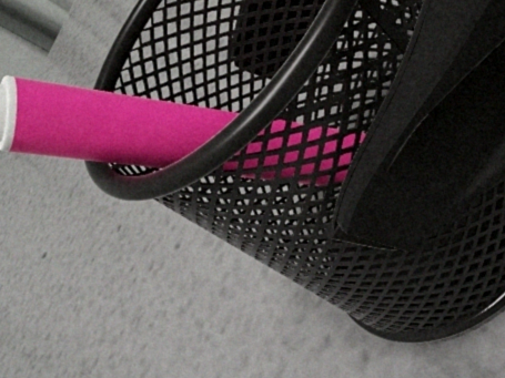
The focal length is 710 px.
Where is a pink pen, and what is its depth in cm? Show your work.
Pixel: (164, 128)
Opposite edges: (101, 161), (112, 93)
Size in the image = sqrt((112 - 101)**2 + (161 - 93)**2) = 69 px
Physical size ~ 1.5 cm
Depth = focal length * physical size / size in the image = 710 * 1.5 / 69 = 15.4 cm
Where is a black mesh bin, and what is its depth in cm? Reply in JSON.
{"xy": [485, 267], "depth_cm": 18.3}
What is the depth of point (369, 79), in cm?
22.9
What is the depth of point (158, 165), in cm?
16.4
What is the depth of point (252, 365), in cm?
25.4
